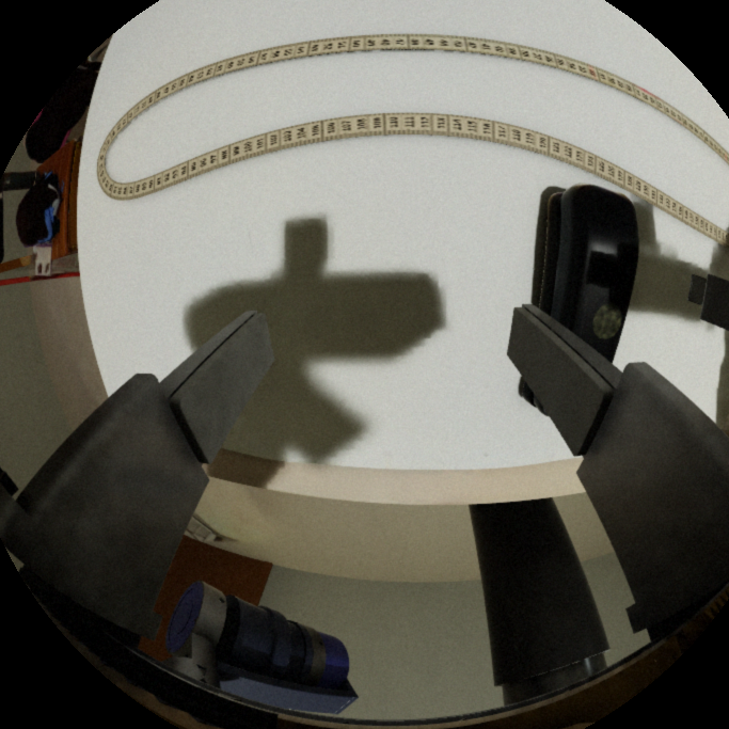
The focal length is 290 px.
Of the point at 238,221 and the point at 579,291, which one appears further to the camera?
the point at 238,221

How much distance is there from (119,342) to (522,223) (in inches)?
14.95

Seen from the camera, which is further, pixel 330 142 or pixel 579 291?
pixel 330 142

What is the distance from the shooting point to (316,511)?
4.920ft

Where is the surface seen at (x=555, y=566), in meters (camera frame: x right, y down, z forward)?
(0.246, 0.270, 0.258)

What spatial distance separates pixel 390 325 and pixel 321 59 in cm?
20.5

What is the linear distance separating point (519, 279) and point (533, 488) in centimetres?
20.6

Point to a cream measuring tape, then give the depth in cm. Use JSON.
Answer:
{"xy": [506, 135], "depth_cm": 12.8}

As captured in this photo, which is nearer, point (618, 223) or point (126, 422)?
point (126, 422)

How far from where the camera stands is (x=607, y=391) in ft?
0.133

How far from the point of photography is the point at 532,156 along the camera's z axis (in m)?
0.133

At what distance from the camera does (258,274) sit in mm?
190

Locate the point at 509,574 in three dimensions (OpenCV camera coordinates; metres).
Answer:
(0.191, 0.287, 0.286)

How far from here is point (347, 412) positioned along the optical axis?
224 mm

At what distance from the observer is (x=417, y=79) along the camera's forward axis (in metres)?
0.122

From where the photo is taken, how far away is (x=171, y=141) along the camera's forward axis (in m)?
0.151

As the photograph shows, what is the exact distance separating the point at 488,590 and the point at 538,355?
16.67 inches

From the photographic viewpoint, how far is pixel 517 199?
5.80 inches
